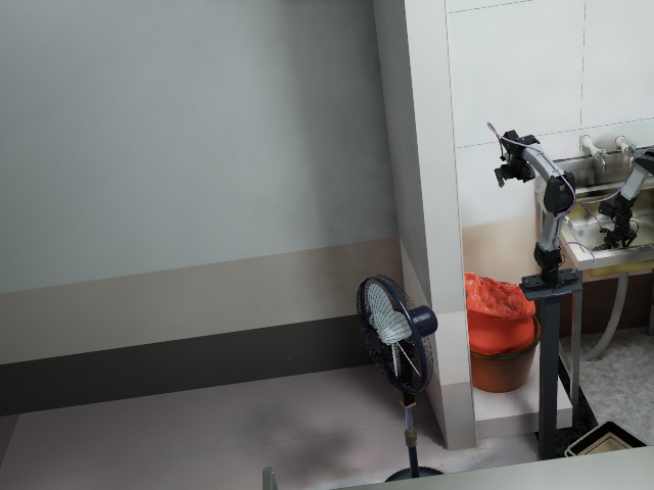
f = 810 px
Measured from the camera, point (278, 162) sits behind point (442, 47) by 3.0 feet.
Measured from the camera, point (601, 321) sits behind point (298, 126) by 2.2 feet.
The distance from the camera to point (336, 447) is 12.3 feet.
